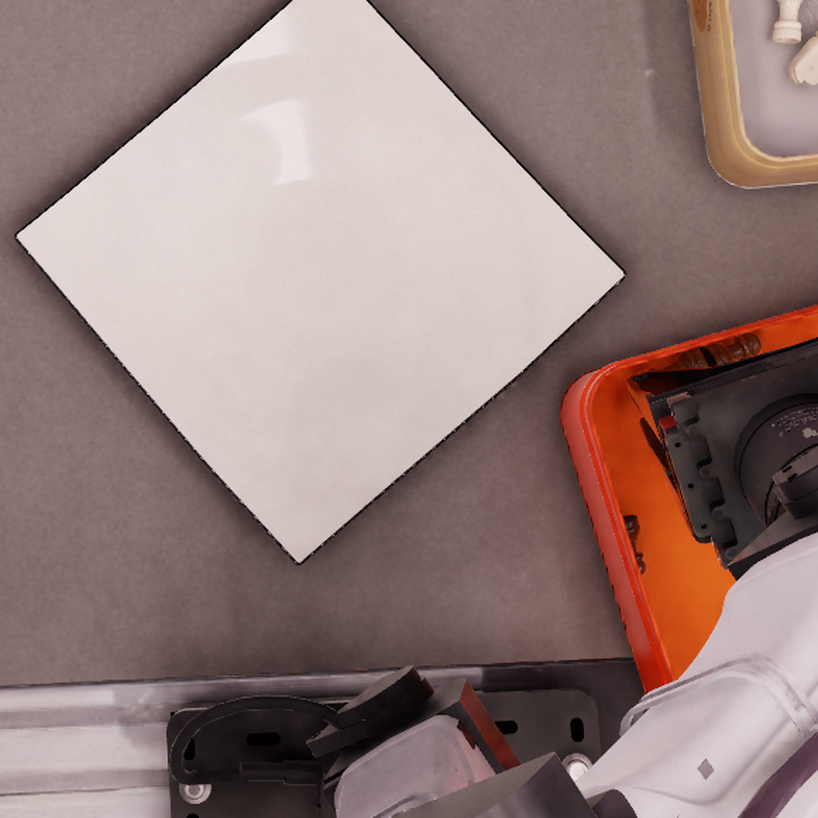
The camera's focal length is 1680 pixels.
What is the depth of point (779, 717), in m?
0.44
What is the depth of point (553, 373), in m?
0.82
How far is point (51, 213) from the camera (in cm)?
82.0
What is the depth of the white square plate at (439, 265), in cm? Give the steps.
Physical size: about 21.2 cm
Edge pixels: (180, 96), (463, 424)
Size in pixels = sqrt((463 - 180)^2 + (424 - 96)^2) = 433 px
Depth = focal length * physical size / size in pixels = 1680 * 21.2 / 433 = 82.3 cm
